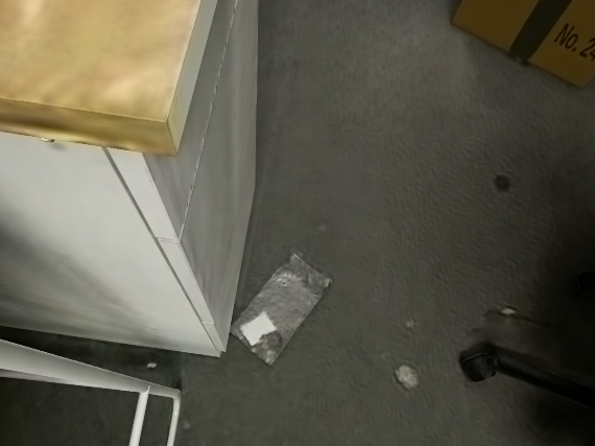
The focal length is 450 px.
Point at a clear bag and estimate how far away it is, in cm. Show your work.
Location: (275, 310)
Endpoints: (248, 348), (311, 267)
Apparent size = √((311 − 248)² + (348 − 267)²) = 103 px
Actual size ≈ 24.1 cm
Depth = focal length × actual size / apparent size = 450 × 24.1 / 103 = 105.3 cm
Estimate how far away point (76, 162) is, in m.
0.223
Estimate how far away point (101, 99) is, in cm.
17.2
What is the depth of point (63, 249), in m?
0.369
